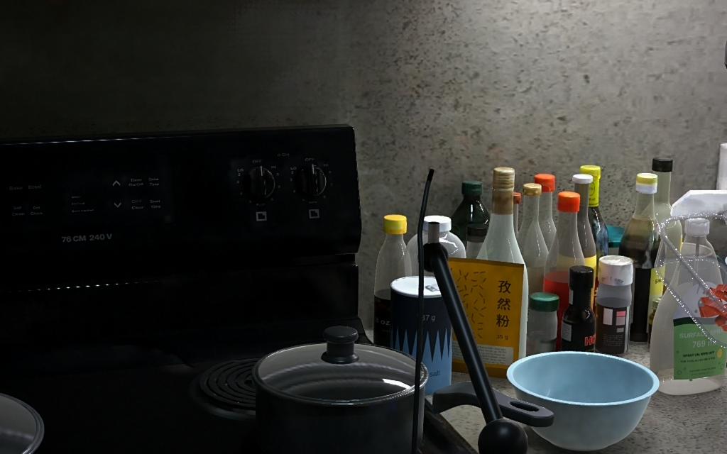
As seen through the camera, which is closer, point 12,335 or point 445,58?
point 12,335

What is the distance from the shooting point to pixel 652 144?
2.196m

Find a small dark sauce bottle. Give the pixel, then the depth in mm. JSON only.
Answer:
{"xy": [576, 316], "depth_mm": 1899}

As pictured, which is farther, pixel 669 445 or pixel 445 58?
pixel 445 58

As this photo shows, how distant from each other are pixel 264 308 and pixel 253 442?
1.177 feet

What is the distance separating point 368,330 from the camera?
2129 millimetres

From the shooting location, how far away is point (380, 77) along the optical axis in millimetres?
2038

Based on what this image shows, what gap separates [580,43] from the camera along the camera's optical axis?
211.8 cm

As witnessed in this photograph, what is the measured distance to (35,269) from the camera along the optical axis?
1823 mm

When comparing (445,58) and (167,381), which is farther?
(445,58)

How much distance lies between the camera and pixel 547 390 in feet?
5.880

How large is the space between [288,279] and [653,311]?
544mm

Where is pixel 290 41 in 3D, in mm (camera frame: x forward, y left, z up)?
(1984, 103, 264)

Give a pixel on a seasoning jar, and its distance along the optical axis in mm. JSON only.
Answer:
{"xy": [613, 303], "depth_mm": 2012}

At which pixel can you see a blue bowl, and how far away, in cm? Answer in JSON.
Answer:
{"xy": [606, 391], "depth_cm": 178.8}

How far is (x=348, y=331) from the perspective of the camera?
1.527 m

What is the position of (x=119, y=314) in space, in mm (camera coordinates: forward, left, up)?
(1877, 328, -118)

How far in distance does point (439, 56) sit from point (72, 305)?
64.5 centimetres

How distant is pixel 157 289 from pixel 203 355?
0.358 ft

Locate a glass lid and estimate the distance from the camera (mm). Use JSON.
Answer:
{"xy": [312, 375], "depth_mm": 1495}

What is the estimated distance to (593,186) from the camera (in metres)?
2.043
